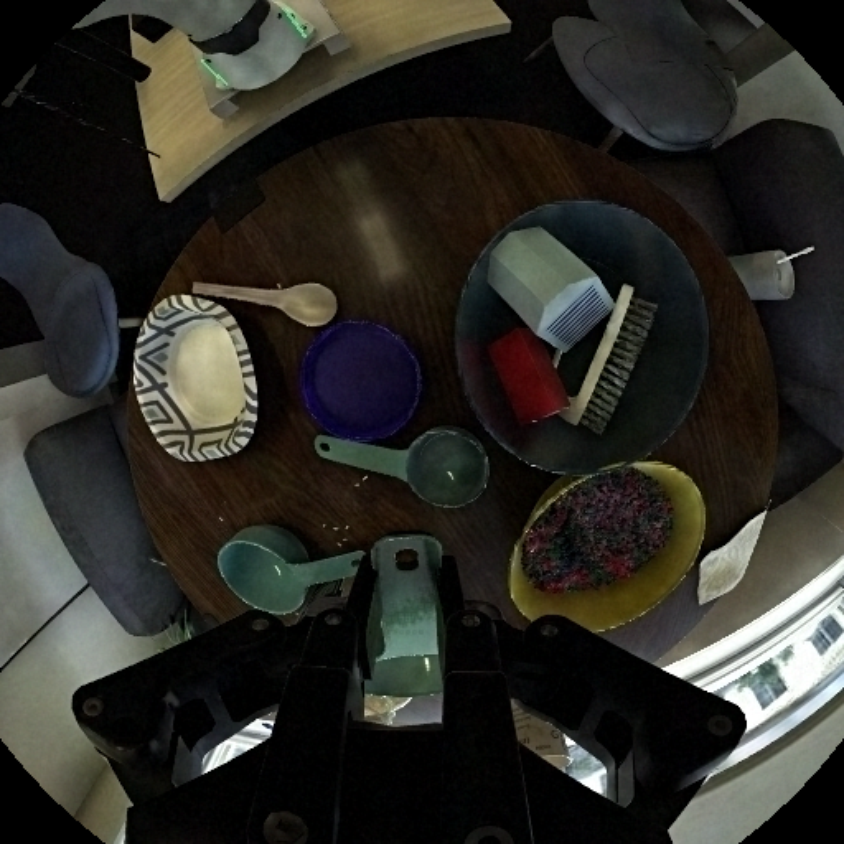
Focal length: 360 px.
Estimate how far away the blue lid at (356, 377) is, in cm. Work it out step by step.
Actual size ≈ 9.7 cm
Edge pixels: (316, 337), (403, 424)
Size in the image = √((403 - 316)² + (424 - 337)²) = 123 px
Distance = focal length · actual size / size in the image = 360 · 9.7 / 123 = 28.4 cm
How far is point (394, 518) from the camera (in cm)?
32.1
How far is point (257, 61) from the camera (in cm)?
30.0
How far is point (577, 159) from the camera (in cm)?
21.3
